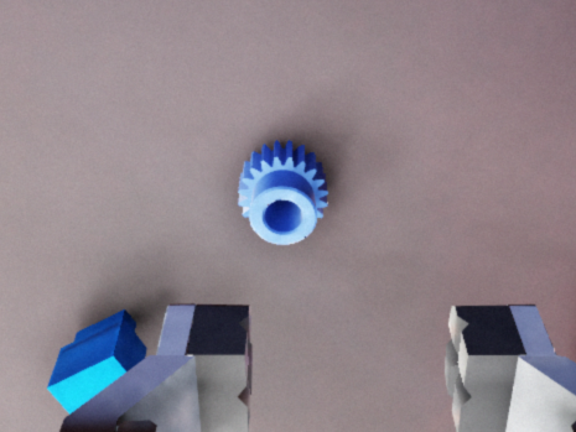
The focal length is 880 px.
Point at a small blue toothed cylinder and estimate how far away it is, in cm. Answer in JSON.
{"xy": [286, 193], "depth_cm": 20.5}
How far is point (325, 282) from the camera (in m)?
0.24
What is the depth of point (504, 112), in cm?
21.7
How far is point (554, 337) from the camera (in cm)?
25.3
